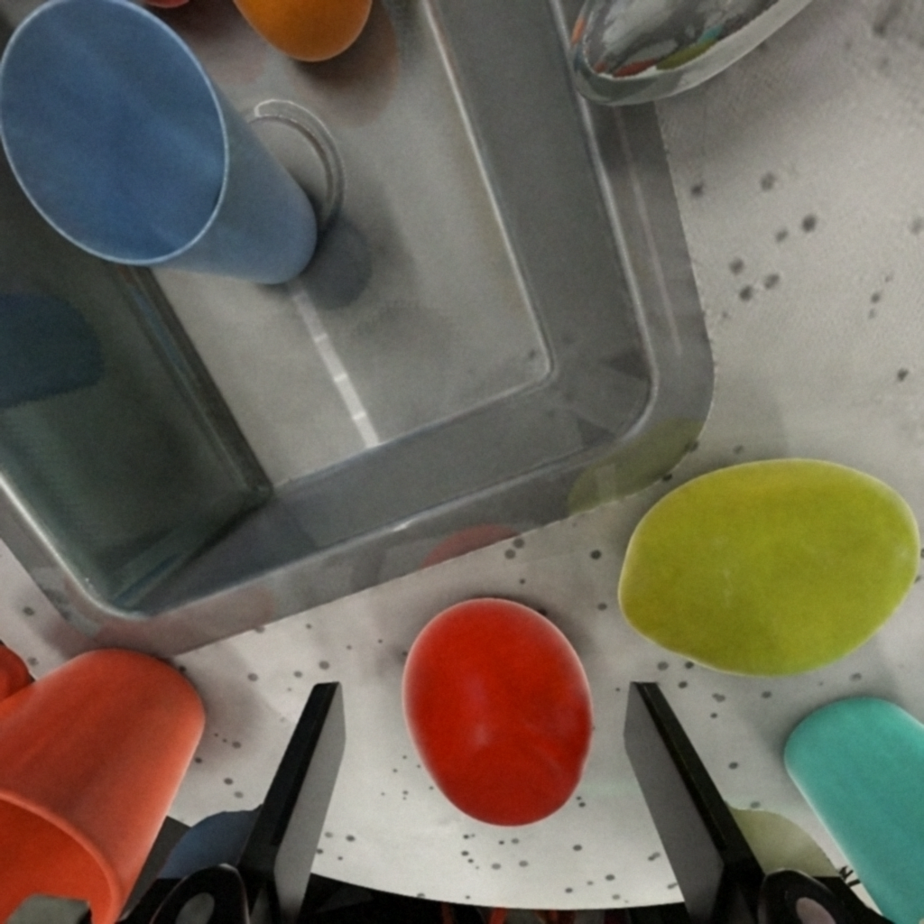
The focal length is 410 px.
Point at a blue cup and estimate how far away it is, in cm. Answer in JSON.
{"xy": [123, 170], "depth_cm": 11.2}
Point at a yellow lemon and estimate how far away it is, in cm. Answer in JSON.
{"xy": [774, 563], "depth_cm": 7.0}
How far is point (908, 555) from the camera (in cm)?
7.0
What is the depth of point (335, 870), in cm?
14.6
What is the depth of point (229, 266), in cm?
11.3
